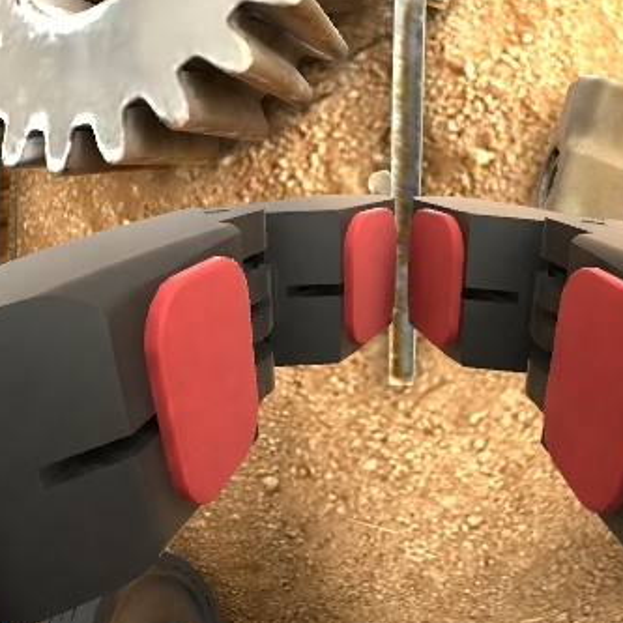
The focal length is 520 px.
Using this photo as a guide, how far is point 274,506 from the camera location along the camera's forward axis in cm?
27.9

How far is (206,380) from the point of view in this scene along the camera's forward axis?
0.237 feet

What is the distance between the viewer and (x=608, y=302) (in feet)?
0.201

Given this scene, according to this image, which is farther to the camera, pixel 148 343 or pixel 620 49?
pixel 620 49

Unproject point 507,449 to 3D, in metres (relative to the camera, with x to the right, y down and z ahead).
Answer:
(0.097, 0.067, 0.236)

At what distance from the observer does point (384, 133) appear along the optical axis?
216 mm

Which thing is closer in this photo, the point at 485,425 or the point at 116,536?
the point at 116,536

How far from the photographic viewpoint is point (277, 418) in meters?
0.263

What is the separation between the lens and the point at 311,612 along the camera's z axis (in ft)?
0.971

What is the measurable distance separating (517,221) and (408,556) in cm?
22.5

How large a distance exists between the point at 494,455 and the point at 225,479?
19.7cm

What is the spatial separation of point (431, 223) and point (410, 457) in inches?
6.20

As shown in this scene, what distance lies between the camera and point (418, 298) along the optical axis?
140mm

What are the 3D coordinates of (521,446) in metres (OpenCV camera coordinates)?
(0.103, 0.065, 0.234)

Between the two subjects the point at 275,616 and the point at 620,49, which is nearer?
the point at 620,49

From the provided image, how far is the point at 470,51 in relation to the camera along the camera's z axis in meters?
0.197

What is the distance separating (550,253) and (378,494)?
0.197 meters

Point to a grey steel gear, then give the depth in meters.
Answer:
(101, 6), 0.151 meters
